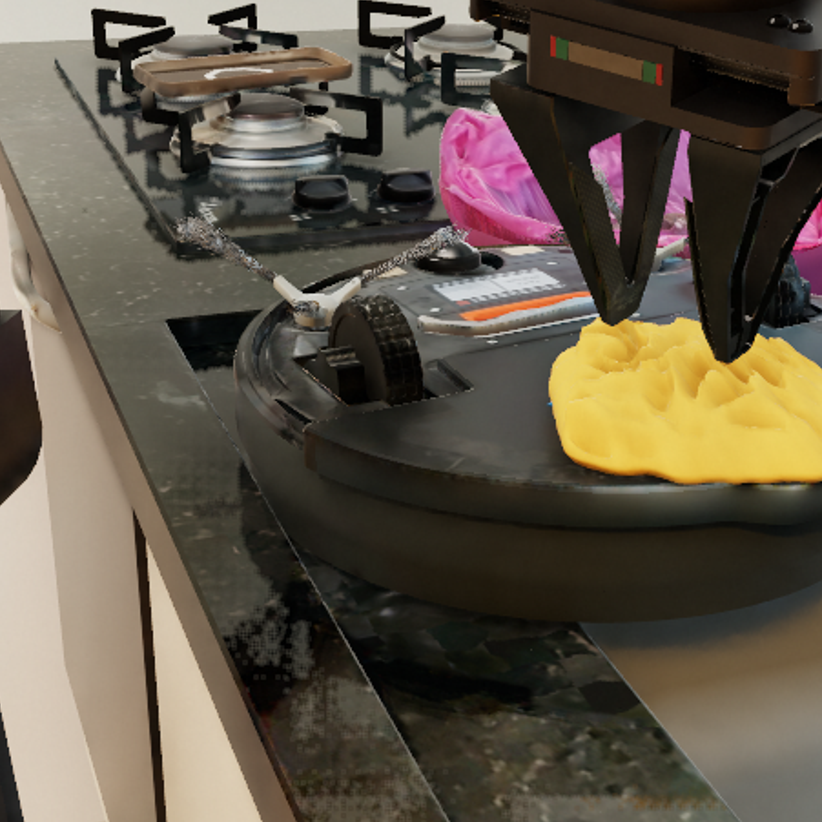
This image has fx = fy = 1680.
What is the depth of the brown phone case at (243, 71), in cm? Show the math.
Real size ≈ 16.1 cm
Endpoints: (138, 81), (351, 62)
Apparent size = sqrt((351 - 138)^2 + (81 - 62)^2) = 214 px
Distance = focal length * real size / apparent size = 1680 * 16.1 / 214 = 126.4 cm
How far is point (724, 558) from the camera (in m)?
0.693
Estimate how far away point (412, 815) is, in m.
0.555
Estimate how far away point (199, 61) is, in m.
1.287
